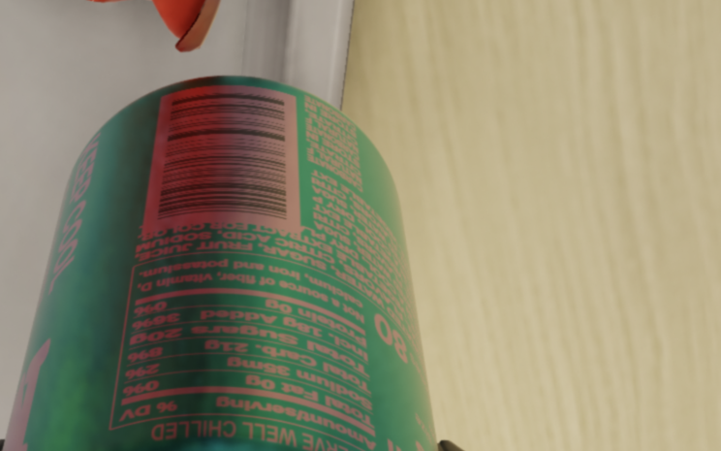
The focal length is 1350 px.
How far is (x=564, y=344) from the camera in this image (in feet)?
1.063

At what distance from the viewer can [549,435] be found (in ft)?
1.101

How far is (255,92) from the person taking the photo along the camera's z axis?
209 millimetres

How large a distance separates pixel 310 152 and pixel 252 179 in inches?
0.59

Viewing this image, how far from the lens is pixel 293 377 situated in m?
0.153

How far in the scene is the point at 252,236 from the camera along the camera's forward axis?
17.5 centimetres

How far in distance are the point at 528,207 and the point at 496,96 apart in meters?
0.028

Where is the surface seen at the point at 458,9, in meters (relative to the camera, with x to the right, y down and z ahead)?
(0.020, -0.045, 0.286)

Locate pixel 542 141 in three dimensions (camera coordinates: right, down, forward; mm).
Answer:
(40, -18, 300)

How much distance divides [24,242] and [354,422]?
6.60 inches

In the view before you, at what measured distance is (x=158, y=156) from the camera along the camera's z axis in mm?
195

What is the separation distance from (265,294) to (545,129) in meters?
0.147

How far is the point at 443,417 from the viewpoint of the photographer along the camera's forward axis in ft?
1.089

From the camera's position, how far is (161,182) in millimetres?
188

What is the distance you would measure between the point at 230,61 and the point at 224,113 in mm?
83

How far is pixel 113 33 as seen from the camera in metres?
0.280

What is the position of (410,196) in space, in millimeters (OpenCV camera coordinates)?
(11, -7, 305)

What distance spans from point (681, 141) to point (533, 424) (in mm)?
80
